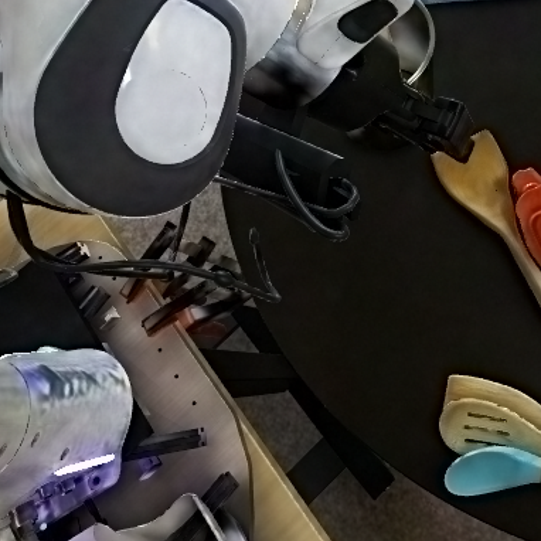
### The surface at [422, 511] and the wooden utensil at [485, 176]: distance? I need it in cm.
93.1 cm.

### The surface at [282, 506] and the blue-headed spoon at [492, 462]: distance? I need it in cm.
23.9 cm.

### The surface at [153, 404] and the surface at [214, 7]: distance? I need it in cm.
56.9 cm.

### The surface at [305, 407] and the surface at [322, 289]: distance? I need it in cm.
71.7 cm.

### The wooden utensil at [485, 176] is how far from the camera? I need it in cm.
60.8 cm.

### What's the depth of the blue-headed spoon at [492, 462] in this frame? I need it in cm.
54.9 cm.

### Depth estimate for the surface at [305, 407], please. I need it in cm.
132.0 cm.

### Tell me which of the surface at [282, 506] and the surface at [214, 7] sits nearer to the lens.
The surface at [214, 7].

